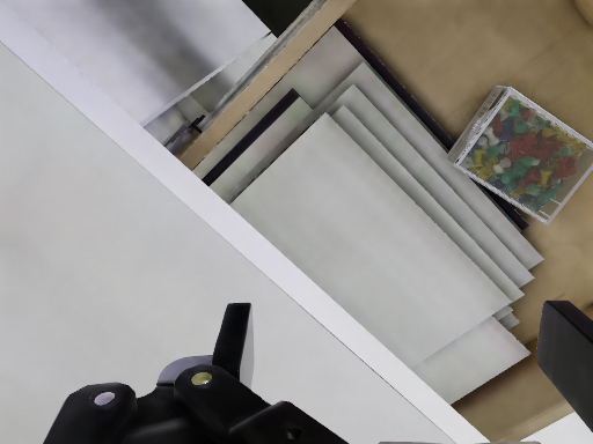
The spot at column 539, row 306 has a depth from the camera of 48cm.
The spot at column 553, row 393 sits 43cm from the camera.
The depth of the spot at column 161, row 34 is 52cm.
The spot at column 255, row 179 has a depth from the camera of 42cm.
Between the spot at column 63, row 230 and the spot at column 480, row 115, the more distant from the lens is the spot at column 480, row 115.
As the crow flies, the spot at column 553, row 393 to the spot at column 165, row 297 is 33cm.
